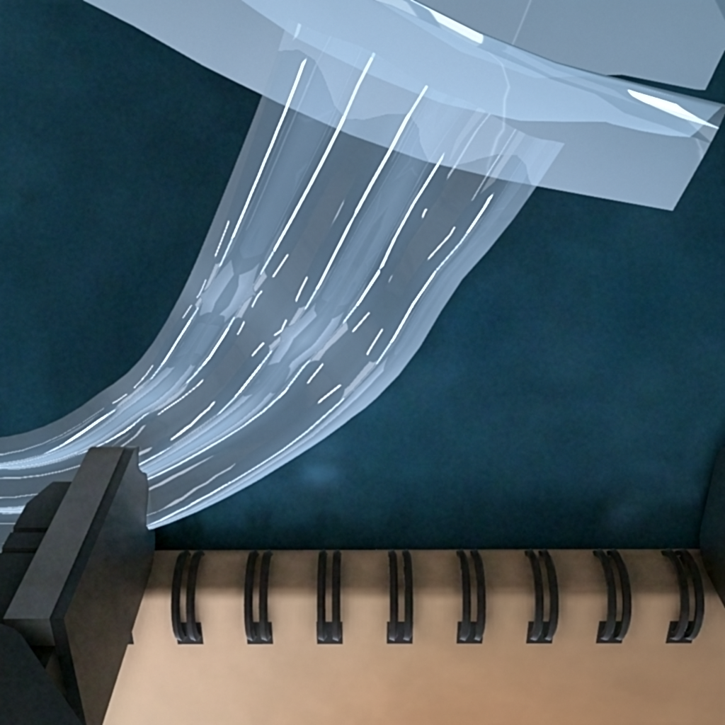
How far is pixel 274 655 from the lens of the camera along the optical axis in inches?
5.37

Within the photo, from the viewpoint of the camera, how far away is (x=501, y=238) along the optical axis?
0.382ft

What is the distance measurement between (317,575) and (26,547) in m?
0.042

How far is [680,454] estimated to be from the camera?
13.2 centimetres

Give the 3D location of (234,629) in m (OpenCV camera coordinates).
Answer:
(-0.020, 0.041, 0.134)

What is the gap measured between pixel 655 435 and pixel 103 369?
82mm

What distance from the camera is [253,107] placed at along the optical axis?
109 mm

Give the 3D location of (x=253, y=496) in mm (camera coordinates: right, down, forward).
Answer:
(-17, 21, 136)

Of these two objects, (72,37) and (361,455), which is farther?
(361,455)

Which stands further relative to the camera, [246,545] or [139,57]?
[246,545]

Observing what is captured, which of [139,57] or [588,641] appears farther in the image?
[588,641]

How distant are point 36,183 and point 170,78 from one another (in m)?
0.023

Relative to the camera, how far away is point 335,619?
129mm

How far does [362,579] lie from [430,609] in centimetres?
1.1

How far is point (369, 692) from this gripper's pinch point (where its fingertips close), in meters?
0.037

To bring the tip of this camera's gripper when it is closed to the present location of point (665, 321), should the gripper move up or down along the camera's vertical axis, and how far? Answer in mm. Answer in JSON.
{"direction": "up", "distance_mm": 23}

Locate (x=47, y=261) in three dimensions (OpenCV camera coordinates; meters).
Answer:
(-0.043, -0.014, 0.118)

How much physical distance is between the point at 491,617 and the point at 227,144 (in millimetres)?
79

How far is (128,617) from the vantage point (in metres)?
0.121

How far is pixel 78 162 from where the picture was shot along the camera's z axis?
112 mm

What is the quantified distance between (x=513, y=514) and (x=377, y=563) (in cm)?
2.3

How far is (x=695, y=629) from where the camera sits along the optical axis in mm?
130

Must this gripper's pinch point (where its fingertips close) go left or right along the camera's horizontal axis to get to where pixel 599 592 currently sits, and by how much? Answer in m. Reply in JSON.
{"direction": "right", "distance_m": 0.025}

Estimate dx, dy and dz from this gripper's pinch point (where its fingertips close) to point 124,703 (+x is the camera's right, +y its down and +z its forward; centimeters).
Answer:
(-4.9, 3.8, 0.3)

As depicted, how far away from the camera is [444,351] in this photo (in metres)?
0.124
